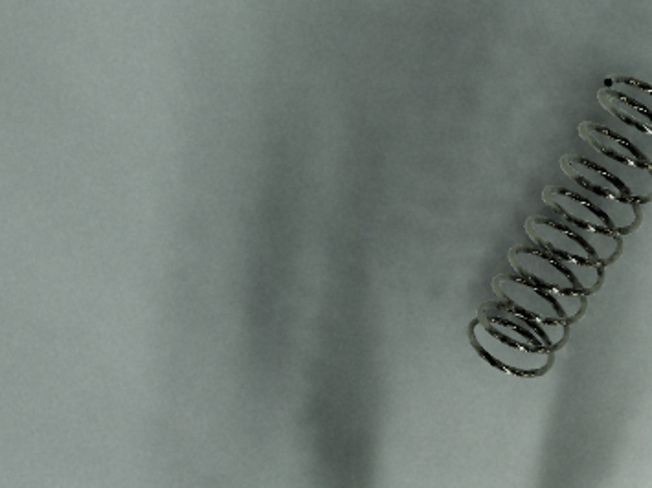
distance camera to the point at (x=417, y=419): 212 millimeters
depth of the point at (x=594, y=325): 198 millimeters
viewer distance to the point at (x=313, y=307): 201 millimeters
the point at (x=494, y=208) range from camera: 188 millimeters
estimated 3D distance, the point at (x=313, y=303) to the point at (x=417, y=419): 31 millimeters
